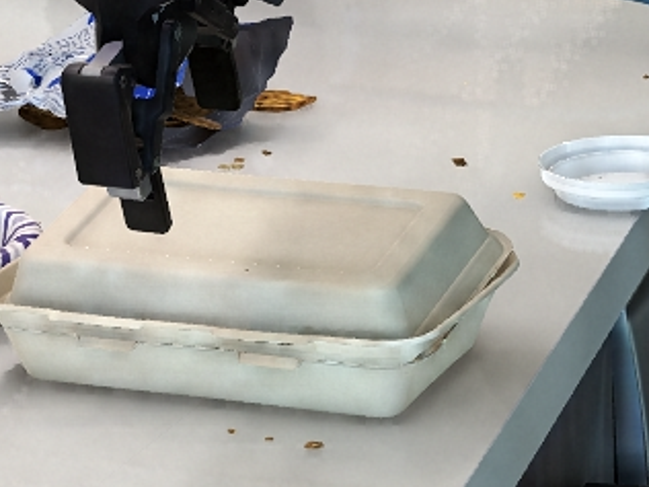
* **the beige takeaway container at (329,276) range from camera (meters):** 1.62
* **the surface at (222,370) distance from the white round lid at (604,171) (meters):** 0.41
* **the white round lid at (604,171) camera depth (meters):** 1.98
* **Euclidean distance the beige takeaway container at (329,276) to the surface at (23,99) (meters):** 0.50
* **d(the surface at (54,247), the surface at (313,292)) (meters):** 0.14
